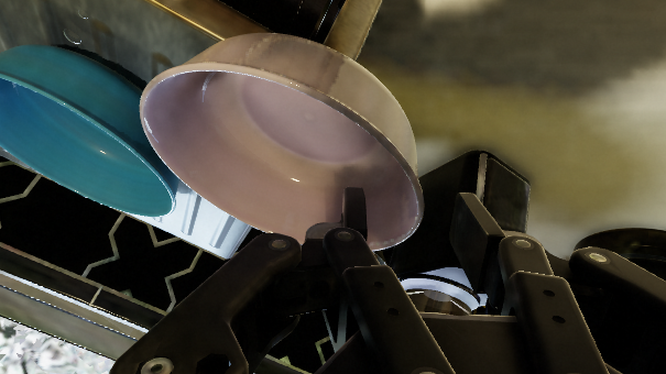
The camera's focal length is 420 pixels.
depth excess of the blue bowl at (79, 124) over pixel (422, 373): 7.7 inches
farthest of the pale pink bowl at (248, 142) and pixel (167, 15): the pale pink bowl at (248, 142)
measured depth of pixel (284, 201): 8.8 inches
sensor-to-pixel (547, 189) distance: 22.7 inches
